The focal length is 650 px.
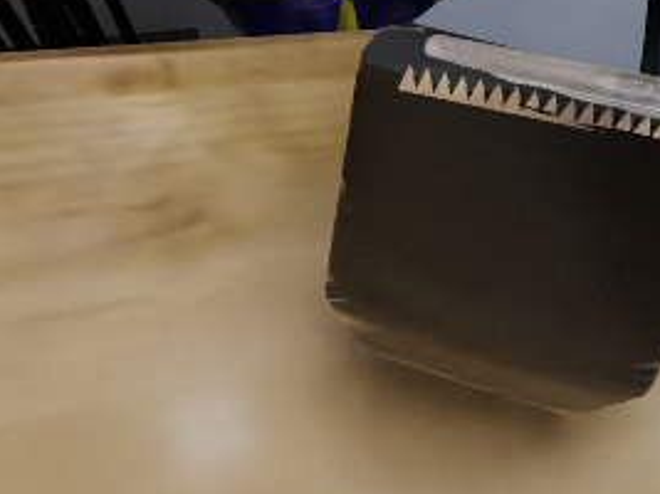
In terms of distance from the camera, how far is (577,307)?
0.222 ft

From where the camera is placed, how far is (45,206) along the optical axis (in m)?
0.137

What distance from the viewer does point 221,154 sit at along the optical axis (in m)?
0.146

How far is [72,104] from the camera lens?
157 mm

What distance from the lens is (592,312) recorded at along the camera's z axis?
2.64 inches

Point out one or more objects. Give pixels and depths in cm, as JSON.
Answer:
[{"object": "black tape dispenser", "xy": [557, 164], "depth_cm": 5.3}]

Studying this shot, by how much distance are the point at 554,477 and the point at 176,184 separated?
0.093m

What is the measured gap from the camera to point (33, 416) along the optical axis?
107mm

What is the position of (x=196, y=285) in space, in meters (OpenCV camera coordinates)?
(-0.023, 0.008, 0.123)

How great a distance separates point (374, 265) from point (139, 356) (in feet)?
0.175

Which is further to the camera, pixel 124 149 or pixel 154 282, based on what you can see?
pixel 124 149

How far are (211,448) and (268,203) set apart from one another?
0.174ft

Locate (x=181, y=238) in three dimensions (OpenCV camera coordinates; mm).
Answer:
(-27, -1, 131)

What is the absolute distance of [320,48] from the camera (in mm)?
173

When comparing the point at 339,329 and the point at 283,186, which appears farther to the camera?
the point at 283,186

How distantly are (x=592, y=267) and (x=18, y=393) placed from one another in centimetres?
9.1

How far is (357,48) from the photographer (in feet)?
0.567
